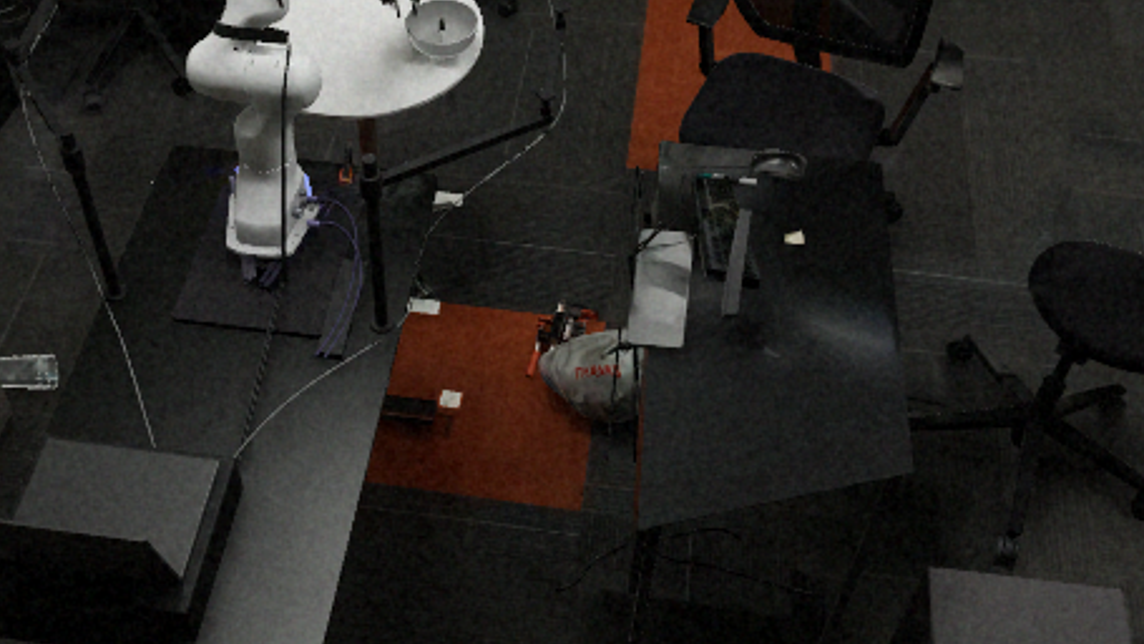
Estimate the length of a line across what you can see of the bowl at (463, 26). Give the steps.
Actual span ≈ 16.9 cm
Opposite edges: (405, 27), (477, 27)
Span in the image = 477 − 405 = 72 px
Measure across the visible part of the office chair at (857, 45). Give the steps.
Actual span ≈ 65.2 cm
Opposite edges: (698, 45), (957, 45)
Span in the image = 957 − 698 = 259 px
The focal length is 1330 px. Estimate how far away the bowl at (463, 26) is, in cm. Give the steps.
Distance from the camera = focal length × actual span ÷ span in the image = 1330 × 16.9 ÷ 72 = 312.2 cm
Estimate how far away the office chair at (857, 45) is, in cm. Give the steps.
Distance from the camera = focal length × actual span ÷ span in the image = 1330 × 65.2 ÷ 259 = 334.8 cm
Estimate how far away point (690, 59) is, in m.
4.269
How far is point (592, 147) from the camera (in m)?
4.016
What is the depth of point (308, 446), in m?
2.427
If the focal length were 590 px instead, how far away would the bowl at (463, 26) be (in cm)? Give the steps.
Distance from the camera = focal length × actual span ÷ span in the image = 590 × 16.9 ÷ 72 = 138.5 cm
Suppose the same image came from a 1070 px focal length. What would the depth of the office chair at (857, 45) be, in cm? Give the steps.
Distance from the camera = focal length × actual span ÷ span in the image = 1070 × 65.2 ÷ 259 = 269.4 cm
